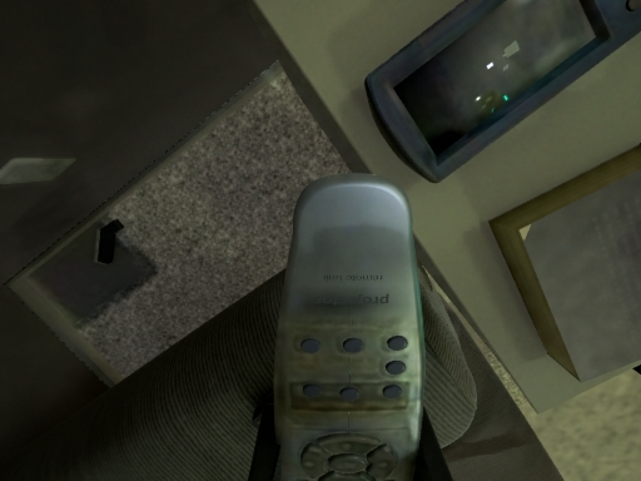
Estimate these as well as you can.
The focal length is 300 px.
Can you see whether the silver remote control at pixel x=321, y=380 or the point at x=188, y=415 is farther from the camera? the point at x=188, y=415
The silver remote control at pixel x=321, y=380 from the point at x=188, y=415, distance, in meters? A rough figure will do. 0.31 m
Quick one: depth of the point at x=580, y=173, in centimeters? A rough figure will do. 17 cm
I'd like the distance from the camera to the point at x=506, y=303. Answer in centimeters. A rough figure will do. 19 cm
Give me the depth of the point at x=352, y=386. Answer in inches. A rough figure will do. 3 in
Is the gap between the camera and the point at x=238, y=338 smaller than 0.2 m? no
